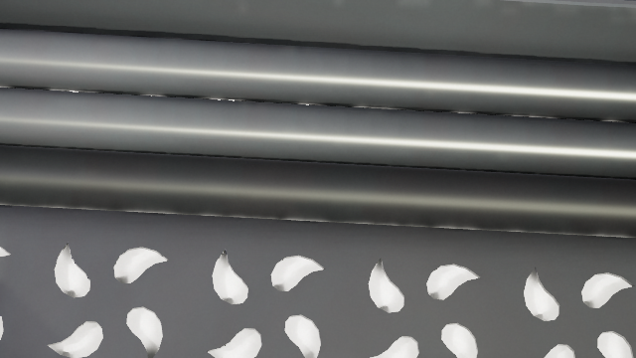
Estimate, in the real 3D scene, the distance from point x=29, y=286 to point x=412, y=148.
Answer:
About 8.7 centimeters, straight-line.
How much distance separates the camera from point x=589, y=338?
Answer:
55.9 centimeters.
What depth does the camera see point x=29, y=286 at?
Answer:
Close to 55.0 centimeters.
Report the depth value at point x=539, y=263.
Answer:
It's roughly 56.3 centimeters from the lens.
